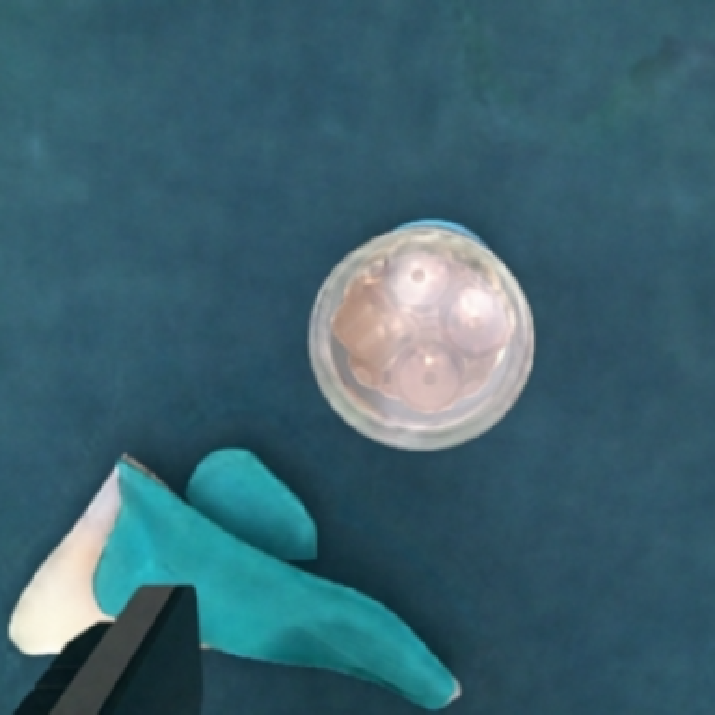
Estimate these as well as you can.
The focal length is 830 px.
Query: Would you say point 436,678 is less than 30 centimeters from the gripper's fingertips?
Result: Yes.
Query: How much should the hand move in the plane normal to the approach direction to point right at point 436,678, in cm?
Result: You'd move 0.7 centimeters left and 12.2 centimeters down.
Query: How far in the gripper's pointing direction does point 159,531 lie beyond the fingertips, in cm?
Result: Around 17.2 centimeters forward.
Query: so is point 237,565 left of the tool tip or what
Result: Yes.
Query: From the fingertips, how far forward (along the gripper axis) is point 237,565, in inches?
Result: Around 6.5 inches to go.
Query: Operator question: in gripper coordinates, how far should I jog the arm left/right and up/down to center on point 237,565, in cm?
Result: To center point 237,565 on the tool axis, the gripper moves 8.0 centimeters left and 7.4 centimeters down.
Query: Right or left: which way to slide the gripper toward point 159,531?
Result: Left.
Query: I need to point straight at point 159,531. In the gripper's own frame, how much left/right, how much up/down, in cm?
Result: It's 11.0 centimeters left and 6.3 centimeters down in the gripper's frame.
